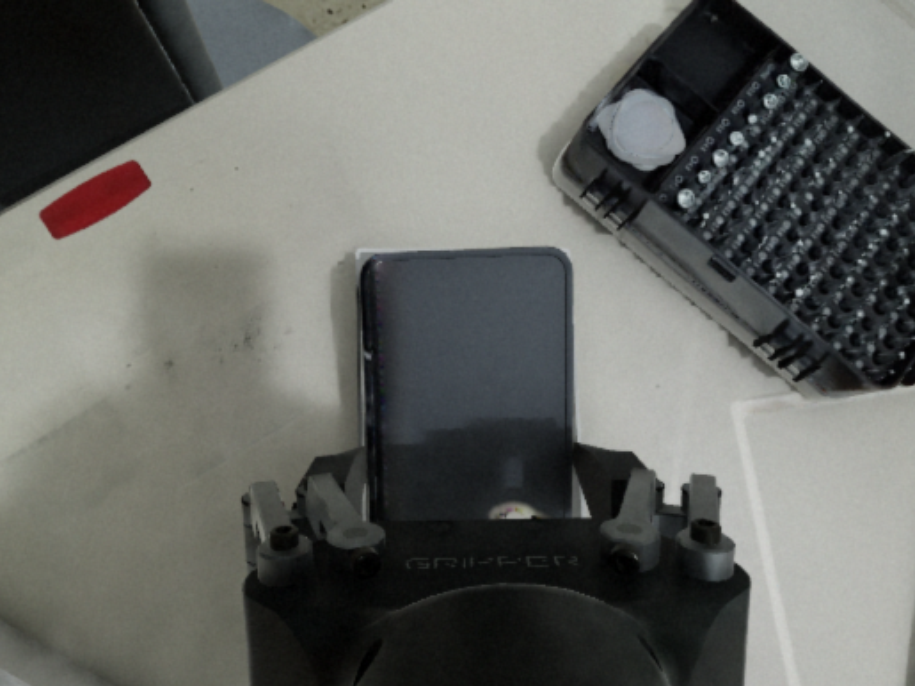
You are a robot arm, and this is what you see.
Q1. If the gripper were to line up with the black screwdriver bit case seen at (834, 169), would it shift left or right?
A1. right

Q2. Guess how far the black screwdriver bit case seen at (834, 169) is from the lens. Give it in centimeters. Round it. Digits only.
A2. 26

